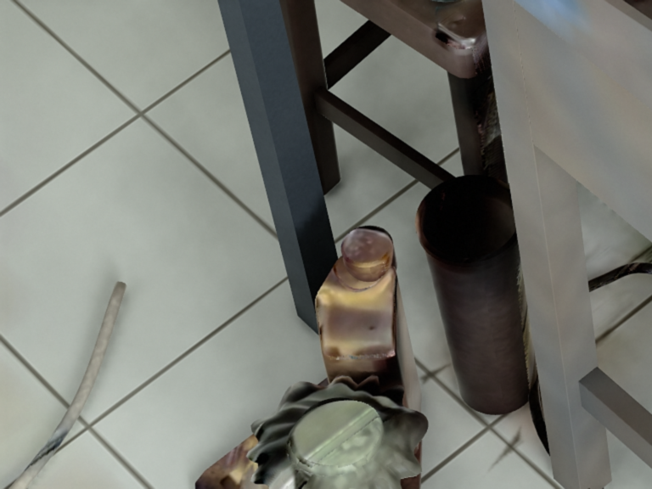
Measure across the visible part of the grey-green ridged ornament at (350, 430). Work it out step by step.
True span: about 17.6 cm
Endpoints: (251, 430), (427, 430)
Span in the image = 427 - 251 = 176 px
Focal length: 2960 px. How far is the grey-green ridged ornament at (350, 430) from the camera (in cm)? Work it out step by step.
Depth = focal length * true span / span in the image = 2960 * 17.6 / 176 = 296.0 cm
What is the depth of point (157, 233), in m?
3.32
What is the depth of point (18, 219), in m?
3.35
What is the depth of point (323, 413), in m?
2.91
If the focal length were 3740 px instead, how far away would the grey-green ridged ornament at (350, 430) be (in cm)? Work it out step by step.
Depth = focal length * true span / span in the image = 3740 * 17.6 / 176 = 374.0 cm
